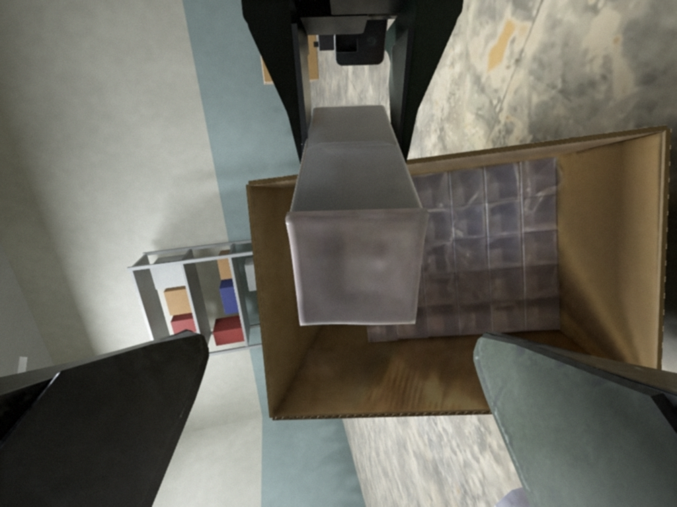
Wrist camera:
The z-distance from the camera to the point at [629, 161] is 13 inches.
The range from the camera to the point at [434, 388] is 16 inches.
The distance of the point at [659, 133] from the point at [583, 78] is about 10 inches.
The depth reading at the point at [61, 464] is 2 inches.
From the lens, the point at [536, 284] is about 20 inches away.
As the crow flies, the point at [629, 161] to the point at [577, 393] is 15 inches.
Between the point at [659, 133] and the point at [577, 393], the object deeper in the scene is the point at [659, 133].
